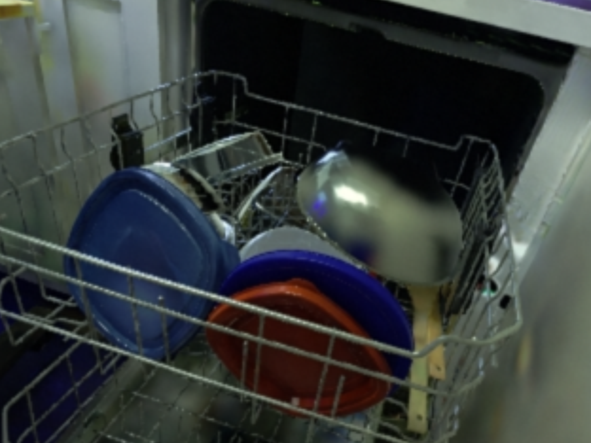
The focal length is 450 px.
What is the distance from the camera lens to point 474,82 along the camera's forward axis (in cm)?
120.7

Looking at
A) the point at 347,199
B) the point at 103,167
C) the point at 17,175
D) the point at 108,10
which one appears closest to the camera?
the point at 347,199

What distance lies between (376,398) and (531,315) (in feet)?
1.313

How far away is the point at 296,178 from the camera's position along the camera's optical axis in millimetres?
639

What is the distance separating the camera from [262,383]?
1.481ft

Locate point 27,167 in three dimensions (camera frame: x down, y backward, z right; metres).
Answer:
(-0.106, -1.041, -0.561)

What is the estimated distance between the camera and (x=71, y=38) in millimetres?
879

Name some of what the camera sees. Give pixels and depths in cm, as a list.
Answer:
- dark blue round lid [355, 296]: 36.5 cm

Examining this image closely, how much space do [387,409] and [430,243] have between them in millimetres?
356

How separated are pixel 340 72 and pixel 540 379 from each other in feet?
3.330

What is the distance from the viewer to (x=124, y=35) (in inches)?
32.64

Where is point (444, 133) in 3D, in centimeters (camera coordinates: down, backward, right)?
(-24.6, -128.8, 43.4)

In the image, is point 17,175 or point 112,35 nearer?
point 112,35

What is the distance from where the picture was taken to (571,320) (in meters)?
0.514

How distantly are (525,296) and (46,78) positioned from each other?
3.132 ft

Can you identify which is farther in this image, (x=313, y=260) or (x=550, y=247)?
(x=550, y=247)

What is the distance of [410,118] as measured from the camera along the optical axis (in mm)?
1305

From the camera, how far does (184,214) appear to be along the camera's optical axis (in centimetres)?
44.5
